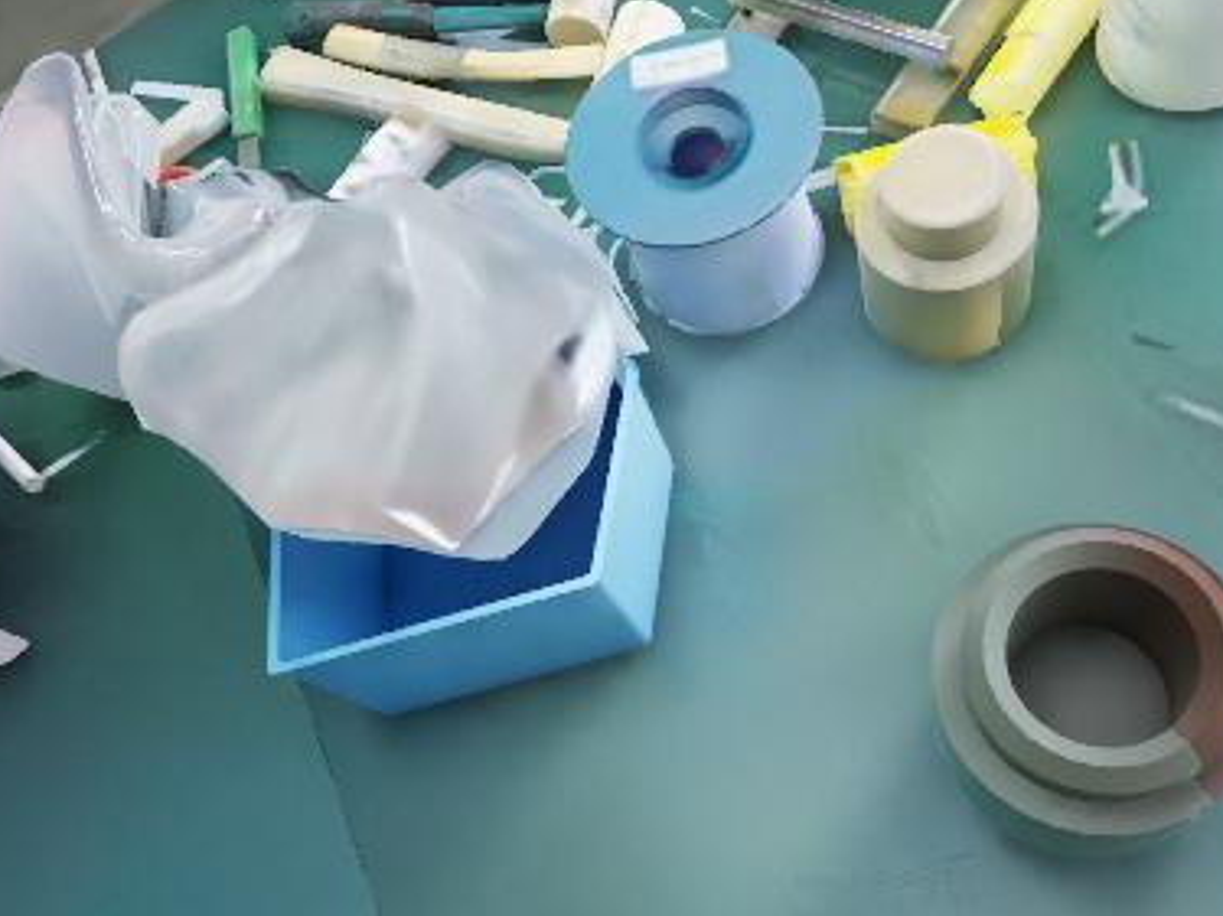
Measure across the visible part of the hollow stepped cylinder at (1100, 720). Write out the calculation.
Actual size ≈ 16.2 cm
Opposite edges: (1100, 525), (1100, 857)
Apparent size = 857 - 525 = 332 px
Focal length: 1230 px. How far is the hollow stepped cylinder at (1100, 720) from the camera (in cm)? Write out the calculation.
Distance = focal length * actual size / apparent size = 1230 * 16.2 / 332 = 60.0 cm
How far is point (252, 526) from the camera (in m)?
0.876
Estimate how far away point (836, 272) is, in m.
0.842
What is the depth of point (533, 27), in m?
0.992
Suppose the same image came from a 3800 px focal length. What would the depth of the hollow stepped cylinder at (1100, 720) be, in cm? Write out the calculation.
Distance = focal length * actual size / apparent size = 3800 * 16.2 / 332 = 185.4 cm
